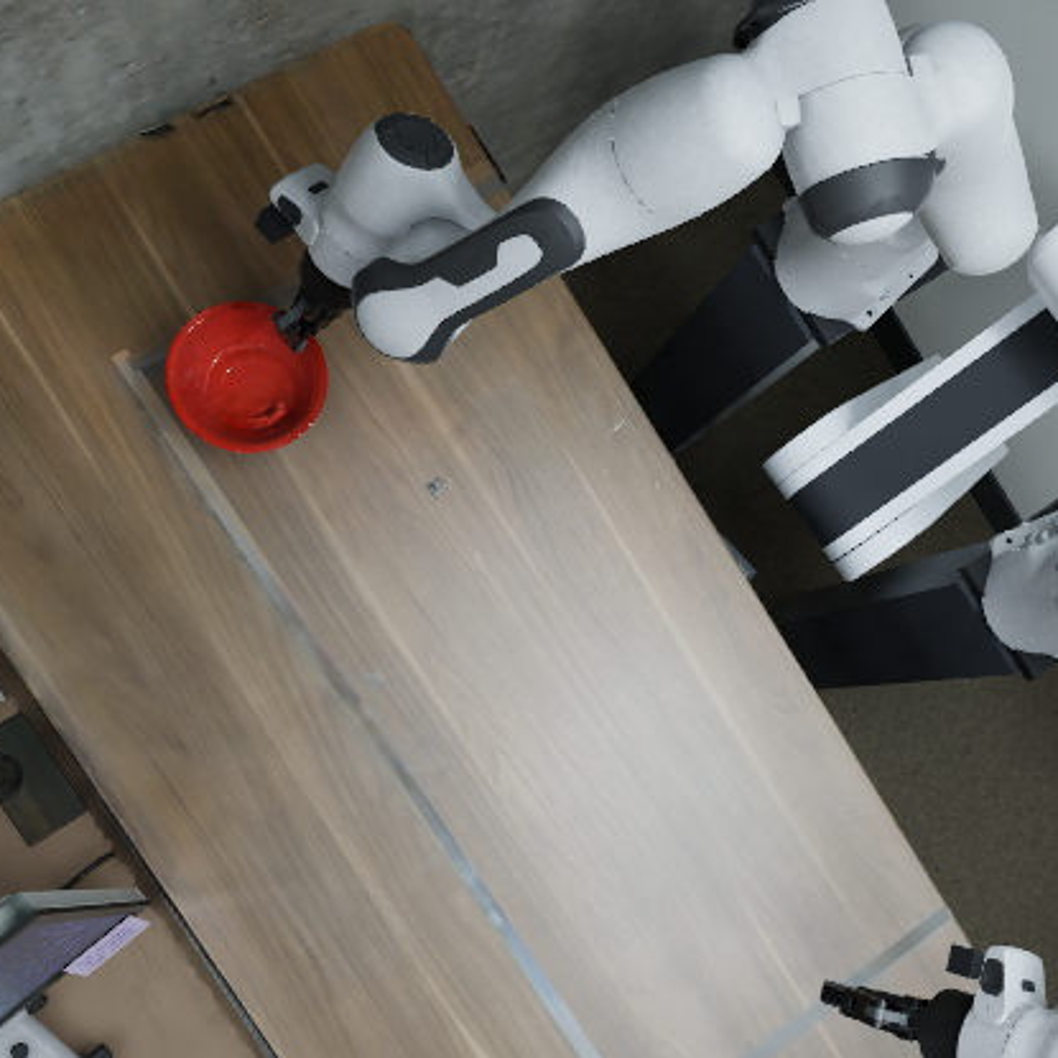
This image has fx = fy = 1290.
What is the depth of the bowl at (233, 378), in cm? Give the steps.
Real size ~ 16.2 cm
Edges: (191, 321), (302, 432)
Size in pixels = sqrt((302 - 191)**2 + (432 - 321)**2) = 157 px
Distance from the camera = focal length * real size / size in pixels = 1290 * 16.2 / 157 = 133.1 cm
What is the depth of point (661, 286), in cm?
250.0
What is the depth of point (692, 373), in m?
1.99
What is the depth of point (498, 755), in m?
1.47
